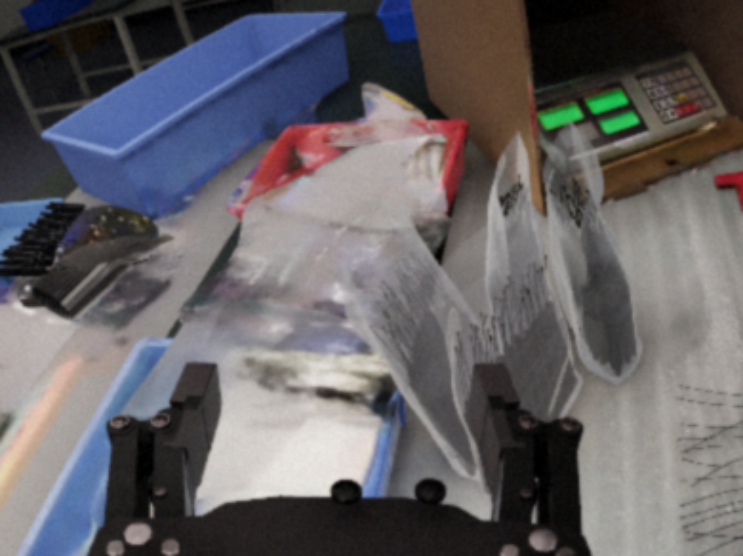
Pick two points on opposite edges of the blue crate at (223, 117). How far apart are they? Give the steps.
True span ≈ 62.3 cm
Opposite edges: (80, 187), (342, 23)
Span in the image = √((342 − 80)² + (187 − 23)²) = 309 px
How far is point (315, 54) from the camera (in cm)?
120.3
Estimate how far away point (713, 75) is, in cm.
87.9
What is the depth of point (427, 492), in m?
0.103
